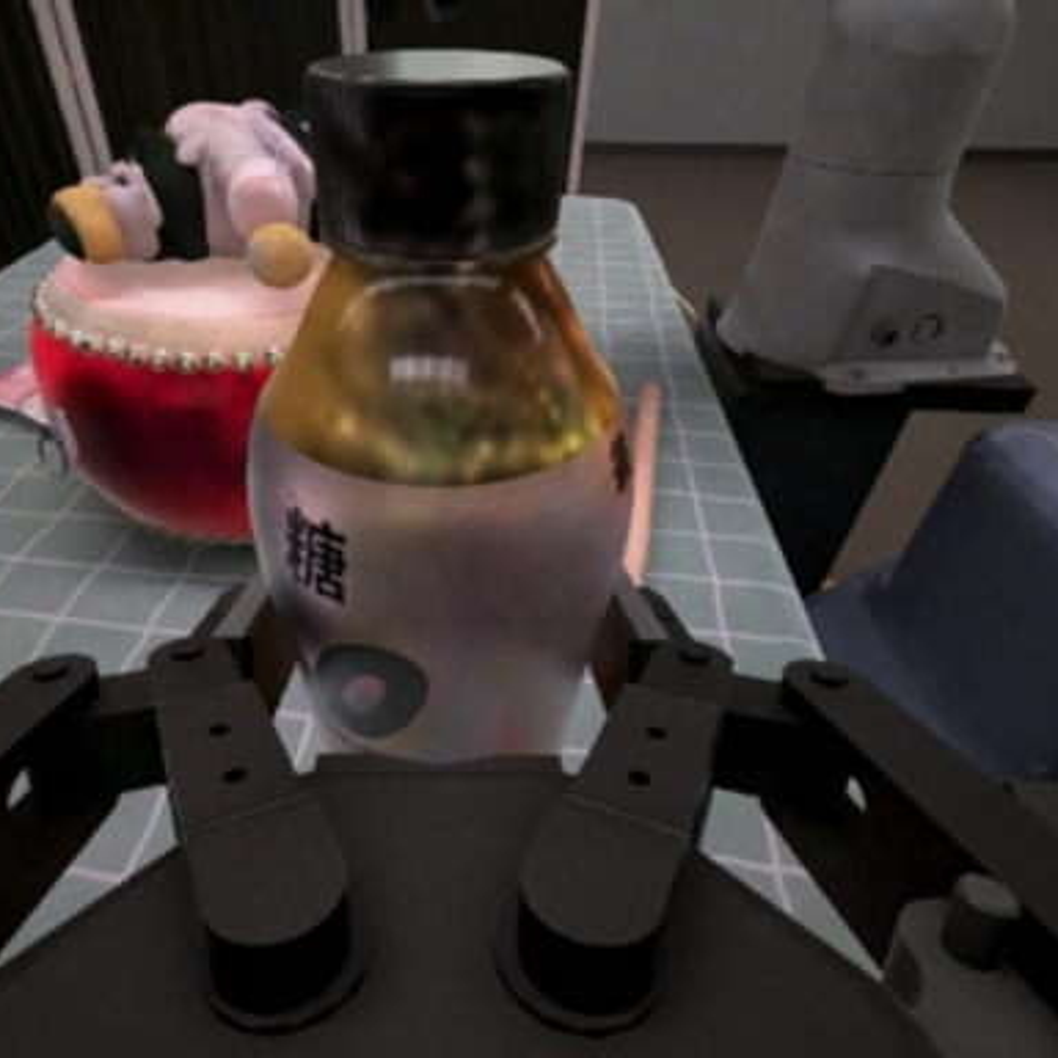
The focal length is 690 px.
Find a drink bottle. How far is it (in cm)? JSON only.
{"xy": [447, 409], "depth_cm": 8.6}
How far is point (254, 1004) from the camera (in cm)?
5.4
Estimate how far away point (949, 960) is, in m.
0.067
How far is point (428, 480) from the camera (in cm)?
8.6
